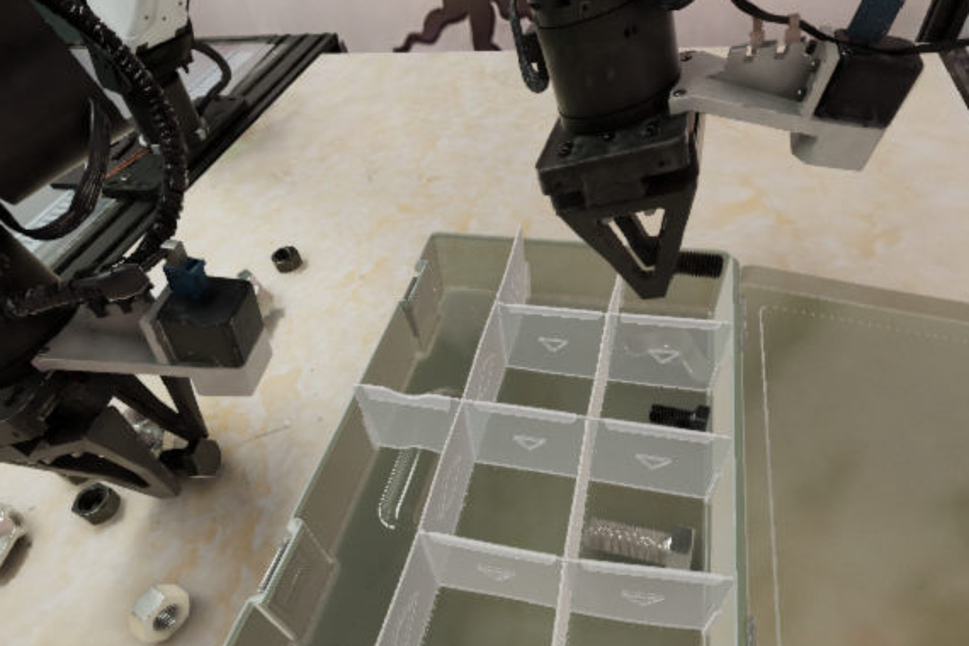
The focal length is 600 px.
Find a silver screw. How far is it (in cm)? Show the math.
Pixel: (658, 548)
Edges: (585, 537), (691, 549)
Size in the image = sqrt((691 - 585)^2 + (549 - 537)^2) = 107 px
True size ≈ 4.9 cm
Distance = focal length * true size / size in the image = 600 * 4.9 / 107 = 27.5 cm
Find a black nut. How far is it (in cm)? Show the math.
Pixel: (106, 512)
Edges: (77, 494), (115, 513)
Size in the image = sqrt((115 - 77)^2 + (513 - 494)^2) = 42 px
True size ≈ 2.4 cm
Distance = focal length * true size / size in the image = 600 * 2.4 / 42 = 34.3 cm
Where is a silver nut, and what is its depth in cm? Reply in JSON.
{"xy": [175, 599], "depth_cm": 29.1}
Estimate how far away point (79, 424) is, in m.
0.272
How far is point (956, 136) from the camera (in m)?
0.503
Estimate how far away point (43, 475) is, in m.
0.373
